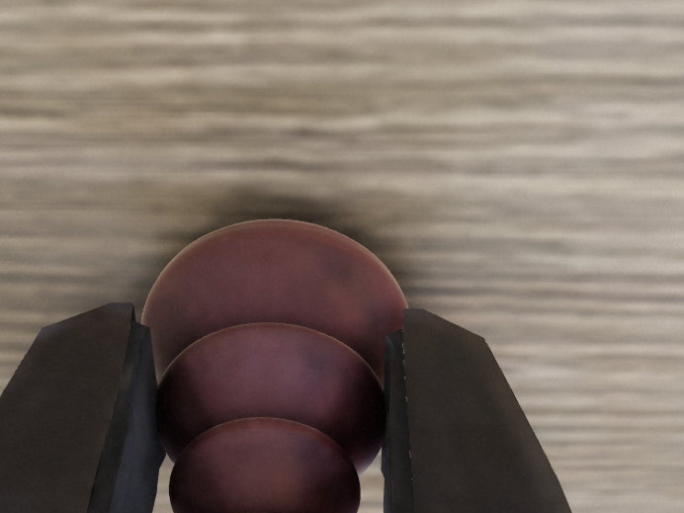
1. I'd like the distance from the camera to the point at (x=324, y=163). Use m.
Depth: 0.138 meters.
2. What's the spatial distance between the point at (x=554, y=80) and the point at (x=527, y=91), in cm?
Just about 0.3 centimeters.
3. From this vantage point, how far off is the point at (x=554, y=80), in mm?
That's 131 millimeters.
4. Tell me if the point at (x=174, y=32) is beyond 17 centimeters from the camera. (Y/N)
N.
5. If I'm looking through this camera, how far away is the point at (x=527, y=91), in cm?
About 13.2 centimeters.
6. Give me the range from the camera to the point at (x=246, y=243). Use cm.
Close to 13.2 centimeters.
